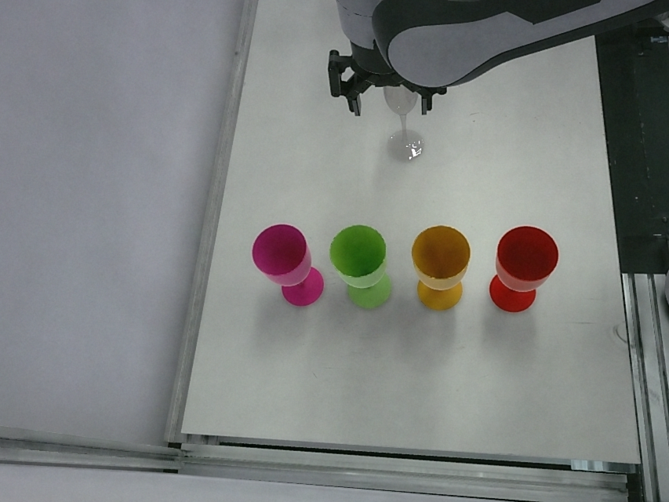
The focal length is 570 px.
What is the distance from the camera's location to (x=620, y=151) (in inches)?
39.63

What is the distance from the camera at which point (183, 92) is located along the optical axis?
3.388ft

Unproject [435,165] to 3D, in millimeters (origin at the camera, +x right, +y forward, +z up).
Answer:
(188, 1051, 158)

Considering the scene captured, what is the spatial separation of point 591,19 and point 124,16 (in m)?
0.689

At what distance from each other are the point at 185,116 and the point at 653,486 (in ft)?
3.175

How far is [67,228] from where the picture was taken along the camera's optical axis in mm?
725

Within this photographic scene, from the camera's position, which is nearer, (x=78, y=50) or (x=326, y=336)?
(x=78, y=50)

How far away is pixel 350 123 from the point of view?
1117mm

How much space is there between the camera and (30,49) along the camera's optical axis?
0.655 metres

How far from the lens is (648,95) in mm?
1036

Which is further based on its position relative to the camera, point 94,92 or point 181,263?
point 181,263

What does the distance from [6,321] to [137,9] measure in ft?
1.676

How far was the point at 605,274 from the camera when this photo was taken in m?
0.924

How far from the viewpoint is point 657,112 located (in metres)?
1.020

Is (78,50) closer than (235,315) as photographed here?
Yes

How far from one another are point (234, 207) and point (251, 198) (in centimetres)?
3.5

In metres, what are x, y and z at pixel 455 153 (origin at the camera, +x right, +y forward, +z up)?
(0.225, 1.055, 0.182)
